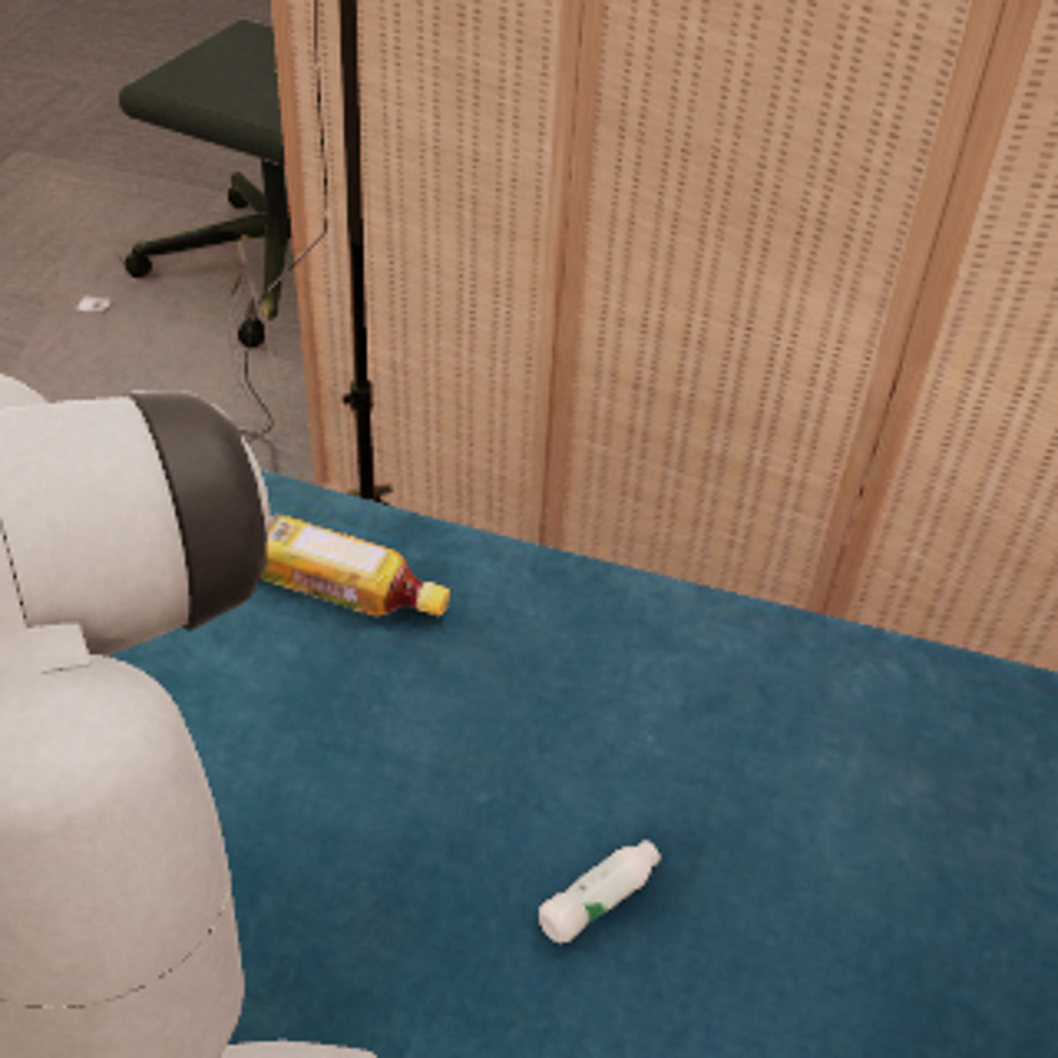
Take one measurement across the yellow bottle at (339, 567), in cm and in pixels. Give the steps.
Real size ≈ 7.1 cm
Endpoints: (329, 601), (350, 536)
Apparent size = √((350 − 329)² + (601 − 536)²) = 68 px
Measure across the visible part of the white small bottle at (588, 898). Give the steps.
Real size ≈ 11.0 cm
Endpoints: (546, 929), (647, 855)
Apparent size = √((647 − 546)² + (929 − 855)²) = 125 px
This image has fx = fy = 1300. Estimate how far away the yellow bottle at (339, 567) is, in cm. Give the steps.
Distance = focal length × real size / apparent size = 1300 × 7.1 / 68 = 135.7 cm
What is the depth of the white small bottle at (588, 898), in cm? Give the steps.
Distance = focal length × real size / apparent size = 1300 × 11.0 / 125 = 114.4 cm
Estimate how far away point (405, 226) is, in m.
1.967
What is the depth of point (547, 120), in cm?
173.0
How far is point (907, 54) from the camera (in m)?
1.351
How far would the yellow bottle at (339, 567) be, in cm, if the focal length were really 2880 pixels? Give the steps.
Distance = focal length × real size / apparent size = 2880 × 7.1 / 68 = 300.7 cm
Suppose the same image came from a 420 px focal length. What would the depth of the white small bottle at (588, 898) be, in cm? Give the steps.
Distance = focal length × real size / apparent size = 420 × 11.0 / 125 = 37.0 cm
